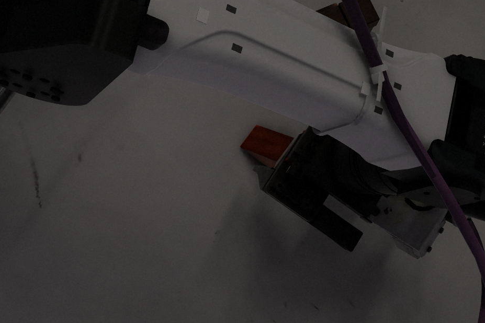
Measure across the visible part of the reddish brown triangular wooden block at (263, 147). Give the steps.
Physical span ≈ 3.5 cm
Edges: (256, 158), (275, 131)
Span in pixels = √((275 - 256)² + (158 - 131)²) = 33 px
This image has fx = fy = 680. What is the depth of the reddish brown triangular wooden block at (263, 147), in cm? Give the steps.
Depth = focal length · physical span / span in pixels = 680 · 3.5 / 33 = 72.1 cm
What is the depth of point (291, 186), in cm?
57.6
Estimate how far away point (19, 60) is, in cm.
33.0
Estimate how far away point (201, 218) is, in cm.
68.6
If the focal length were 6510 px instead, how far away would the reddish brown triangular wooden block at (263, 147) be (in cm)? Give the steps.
Depth = focal length · physical span / span in pixels = 6510 · 3.5 / 33 = 690.5 cm
